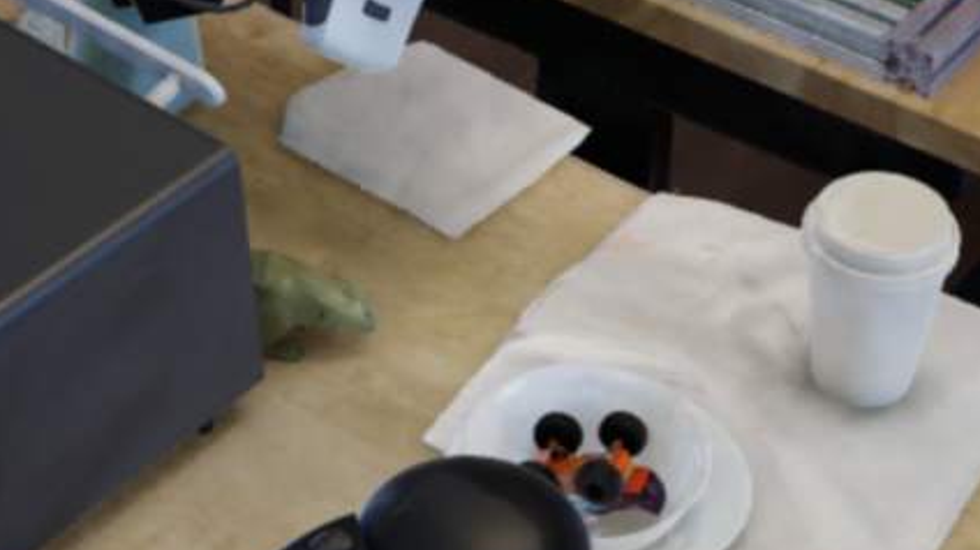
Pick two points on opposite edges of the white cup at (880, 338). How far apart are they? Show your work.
Actual size ≈ 6.3 cm
Opposite edges: (811, 328), (921, 345)
Apparent size = √((921 - 811)² + (345 - 328)²) = 111 px
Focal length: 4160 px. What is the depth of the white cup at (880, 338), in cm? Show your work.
Depth = focal length × actual size / apparent size = 4160 × 6.3 / 111 = 236.1 cm
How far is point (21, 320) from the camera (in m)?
2.154
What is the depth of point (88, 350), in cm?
221.7
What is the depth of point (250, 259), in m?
2.309
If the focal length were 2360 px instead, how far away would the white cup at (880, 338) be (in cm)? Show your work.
Depth = focal length × actual size / apparent size = 2360 × 6.3 / 111 = 133.9 cm
